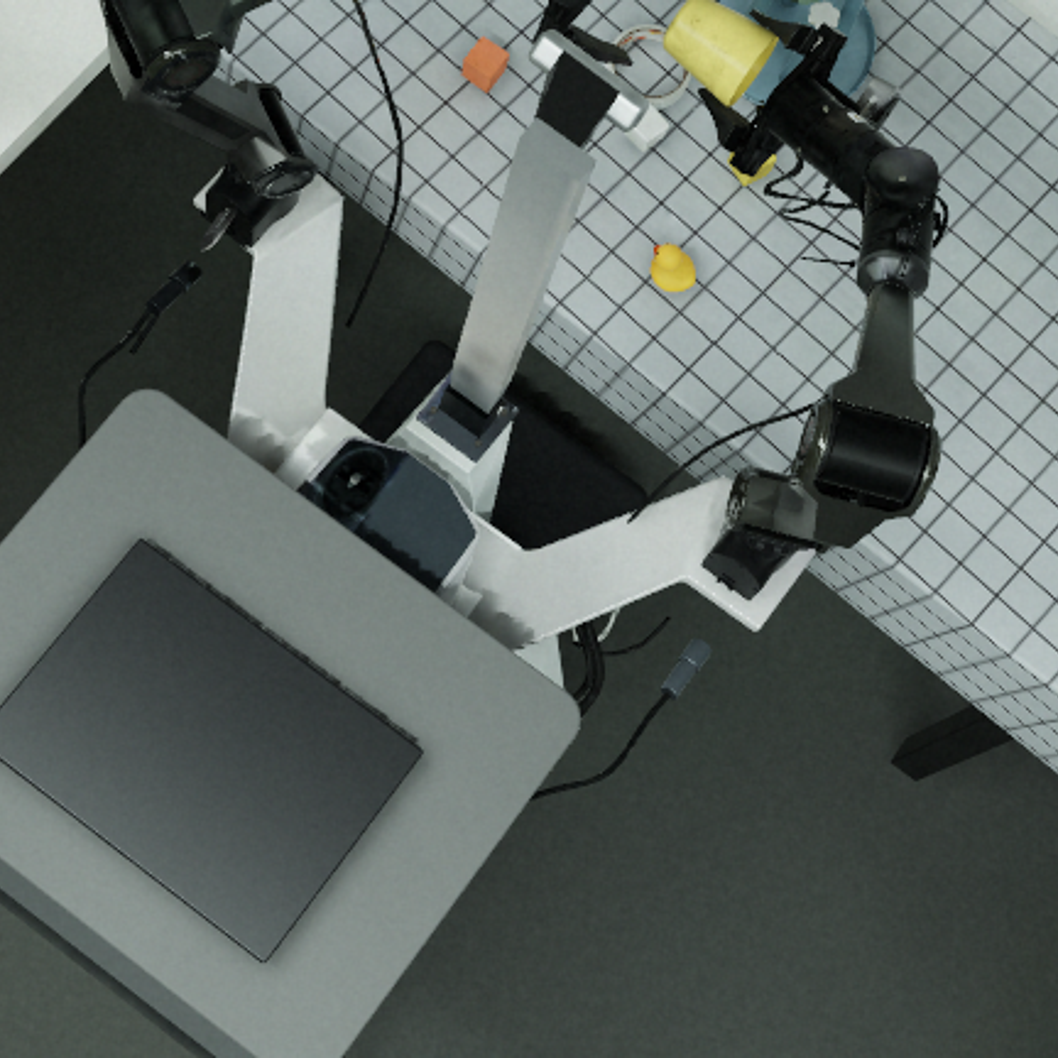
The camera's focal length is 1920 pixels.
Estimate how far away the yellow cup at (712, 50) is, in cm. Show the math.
True size ≈ 6.7 cm
Opposite edges: (694, 77), (738, 12)
Apparent size = √((738 − 694)² + (77 − 12)²) = 78 px
Distance from the camera = focal length × true size ÷ apparent size = 1920 × 6.7 ÷ 78 = 164.9 cm
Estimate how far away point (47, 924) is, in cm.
224.6
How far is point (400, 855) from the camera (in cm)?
168.5
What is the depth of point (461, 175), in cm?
197.7
